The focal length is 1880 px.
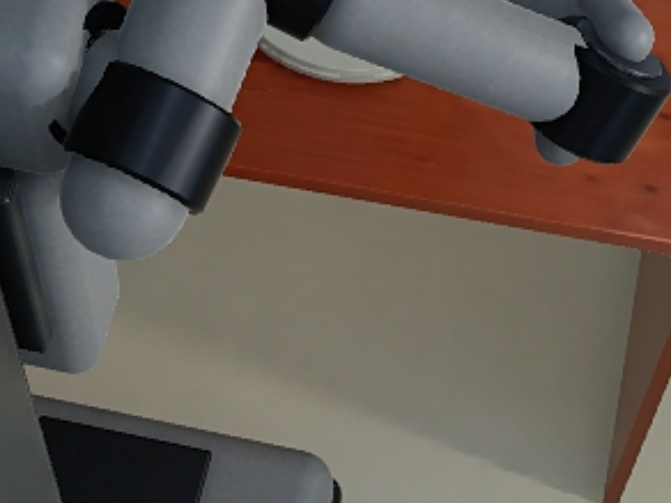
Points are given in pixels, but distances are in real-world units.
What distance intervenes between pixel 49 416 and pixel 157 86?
1059 mm

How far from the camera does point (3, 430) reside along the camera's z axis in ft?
4.37

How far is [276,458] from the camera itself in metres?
2.10

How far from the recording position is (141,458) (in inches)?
82.05

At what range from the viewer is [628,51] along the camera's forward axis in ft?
3.96

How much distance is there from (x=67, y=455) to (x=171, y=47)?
1044mm

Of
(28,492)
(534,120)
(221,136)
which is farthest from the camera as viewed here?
(28,492)

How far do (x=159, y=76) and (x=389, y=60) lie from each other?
15.2 centimetres

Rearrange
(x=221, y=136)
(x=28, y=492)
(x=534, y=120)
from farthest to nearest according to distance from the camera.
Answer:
(x=28, y=492) → (x=534, y=120) → (x=221, y=136)

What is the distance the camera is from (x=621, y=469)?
219.3 centimetres

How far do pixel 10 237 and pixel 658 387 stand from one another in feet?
3.13

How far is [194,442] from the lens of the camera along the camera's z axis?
6.904 ft

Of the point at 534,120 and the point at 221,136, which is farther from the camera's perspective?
the point at 534,120

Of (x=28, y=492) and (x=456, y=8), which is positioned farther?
(x=28, y=492)

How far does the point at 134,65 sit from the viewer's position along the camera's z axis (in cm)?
112.2

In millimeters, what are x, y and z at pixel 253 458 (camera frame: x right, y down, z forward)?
(-91, 230, 2095)

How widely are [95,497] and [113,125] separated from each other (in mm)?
1018

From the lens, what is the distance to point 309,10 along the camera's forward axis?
1.15m

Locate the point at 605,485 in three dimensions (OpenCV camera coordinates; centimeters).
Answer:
(33.0, 28.6, 230.3)

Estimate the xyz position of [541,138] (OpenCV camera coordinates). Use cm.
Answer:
(13.7, -7.5, 125.0)

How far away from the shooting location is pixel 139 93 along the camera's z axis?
1112 millimetres

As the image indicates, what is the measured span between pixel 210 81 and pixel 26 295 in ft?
0.84
